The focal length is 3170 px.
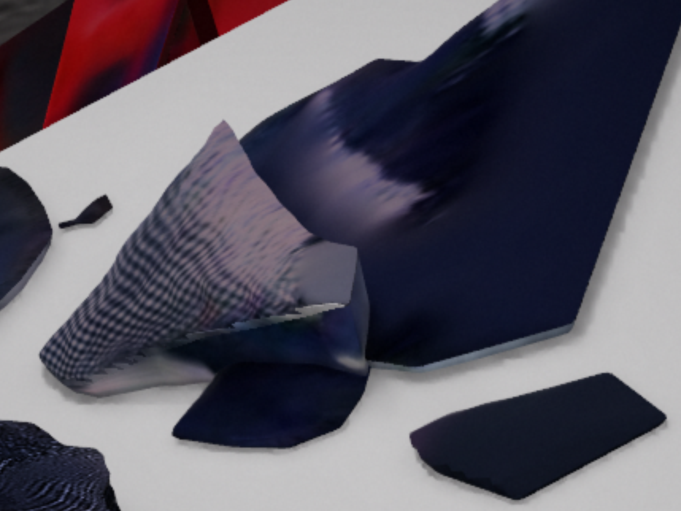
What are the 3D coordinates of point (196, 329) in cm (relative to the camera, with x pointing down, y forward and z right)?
(9.1, 388.9, -17.7)

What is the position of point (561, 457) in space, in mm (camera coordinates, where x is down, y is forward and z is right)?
(231, 3620, 252)

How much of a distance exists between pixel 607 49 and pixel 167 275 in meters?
0.723

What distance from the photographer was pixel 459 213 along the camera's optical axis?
4.019m

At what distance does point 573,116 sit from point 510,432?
0.647 m

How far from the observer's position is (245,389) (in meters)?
3.851

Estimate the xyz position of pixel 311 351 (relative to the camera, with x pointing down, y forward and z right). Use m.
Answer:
(0.117, 3.860, -0.035)

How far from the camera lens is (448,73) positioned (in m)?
4.324

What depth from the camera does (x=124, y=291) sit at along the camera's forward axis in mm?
4004

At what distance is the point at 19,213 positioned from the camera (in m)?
4.317

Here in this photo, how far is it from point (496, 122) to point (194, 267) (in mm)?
500

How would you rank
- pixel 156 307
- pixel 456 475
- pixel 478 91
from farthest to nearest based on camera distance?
pixel 478 91 → pixel 156 307 → pixel 456 475

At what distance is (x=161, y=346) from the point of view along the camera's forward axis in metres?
3.914

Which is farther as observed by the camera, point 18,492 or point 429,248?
point 429,248

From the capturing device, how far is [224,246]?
12.956ft

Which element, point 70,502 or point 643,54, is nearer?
point 70,502

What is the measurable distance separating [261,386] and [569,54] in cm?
74.4

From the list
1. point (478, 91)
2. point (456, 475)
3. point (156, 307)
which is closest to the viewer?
point (456, 475)

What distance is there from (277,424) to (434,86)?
697 mm

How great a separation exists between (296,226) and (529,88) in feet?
1.507

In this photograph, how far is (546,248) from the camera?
12.923 feet

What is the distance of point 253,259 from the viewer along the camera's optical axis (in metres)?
3.901

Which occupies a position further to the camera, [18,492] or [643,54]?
[643,54]
